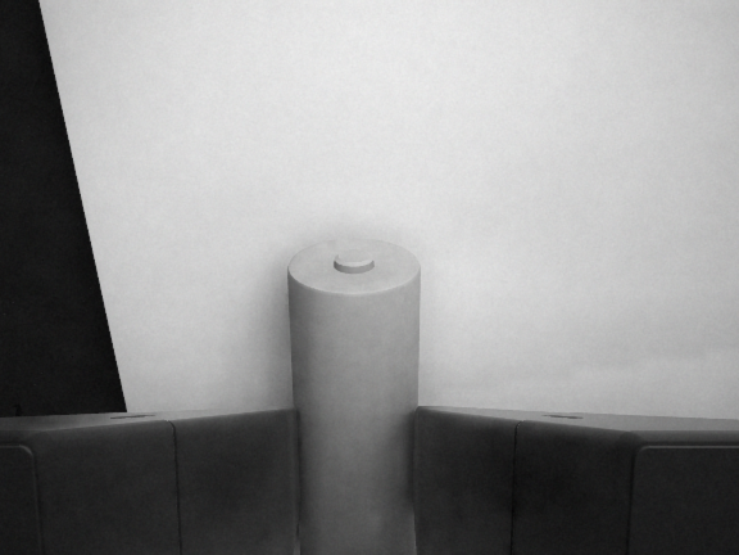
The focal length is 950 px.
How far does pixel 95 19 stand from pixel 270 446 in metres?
0.055

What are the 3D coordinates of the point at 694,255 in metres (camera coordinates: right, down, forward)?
(0.043, -0.003, 0.126)

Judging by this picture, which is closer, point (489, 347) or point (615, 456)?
point (615, 456)

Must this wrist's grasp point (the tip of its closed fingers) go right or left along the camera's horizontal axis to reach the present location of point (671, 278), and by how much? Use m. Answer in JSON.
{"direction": "right", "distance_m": 0.041}

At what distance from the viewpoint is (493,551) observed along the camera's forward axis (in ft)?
0.240

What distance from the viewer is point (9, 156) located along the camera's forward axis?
0.418 ft

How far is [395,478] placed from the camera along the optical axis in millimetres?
113

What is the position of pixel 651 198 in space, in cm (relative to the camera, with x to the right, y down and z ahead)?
(3.6, -1.0, 12.2)

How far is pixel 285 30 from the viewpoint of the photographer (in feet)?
0.372

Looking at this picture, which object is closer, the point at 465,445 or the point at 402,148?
the point at 465,445

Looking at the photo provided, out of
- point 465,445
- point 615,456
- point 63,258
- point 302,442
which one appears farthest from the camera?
point 63,258

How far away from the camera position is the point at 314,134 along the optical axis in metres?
0.119

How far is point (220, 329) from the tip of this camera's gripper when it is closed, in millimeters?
26

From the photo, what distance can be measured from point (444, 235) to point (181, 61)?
4.0cm

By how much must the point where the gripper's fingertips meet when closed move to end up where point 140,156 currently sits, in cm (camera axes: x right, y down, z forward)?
(-2.9, -3.5, 0.0)

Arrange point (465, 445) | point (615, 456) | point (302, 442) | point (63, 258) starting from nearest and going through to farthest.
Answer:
point (615, 456) → point (465, 445) → point (302, 442) → point (63, 258)

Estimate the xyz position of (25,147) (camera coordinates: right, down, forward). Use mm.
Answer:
(-46, -17, 127)

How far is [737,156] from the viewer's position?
12.0 cm

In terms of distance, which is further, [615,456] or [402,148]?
[402,148]

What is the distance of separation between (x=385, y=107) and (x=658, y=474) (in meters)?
0.079

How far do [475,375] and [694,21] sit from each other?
5.4 cm

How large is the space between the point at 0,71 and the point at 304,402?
0.059 meters

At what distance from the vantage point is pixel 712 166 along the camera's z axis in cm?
12.1

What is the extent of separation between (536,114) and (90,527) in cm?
8.2

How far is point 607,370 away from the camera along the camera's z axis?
0.437ft

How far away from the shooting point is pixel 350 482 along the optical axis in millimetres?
111
